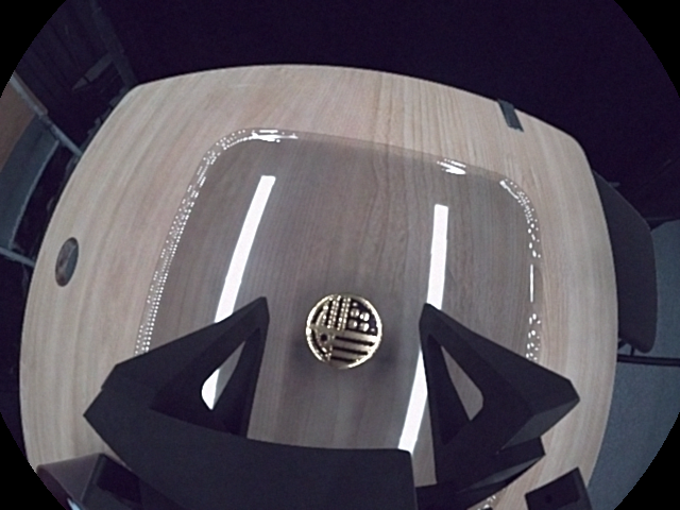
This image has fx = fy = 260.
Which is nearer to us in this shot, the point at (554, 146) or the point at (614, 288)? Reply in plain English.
Closer: the point at (614, 288)
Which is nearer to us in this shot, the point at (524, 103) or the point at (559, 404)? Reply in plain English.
Closer: the point at (559, 404)
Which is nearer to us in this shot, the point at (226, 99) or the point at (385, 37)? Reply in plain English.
Closer: the point at (226, 99)
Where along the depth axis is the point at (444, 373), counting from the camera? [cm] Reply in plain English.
Maybe 9.3 cm.
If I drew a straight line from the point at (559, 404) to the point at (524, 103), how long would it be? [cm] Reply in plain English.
About 144.6 cm apart.
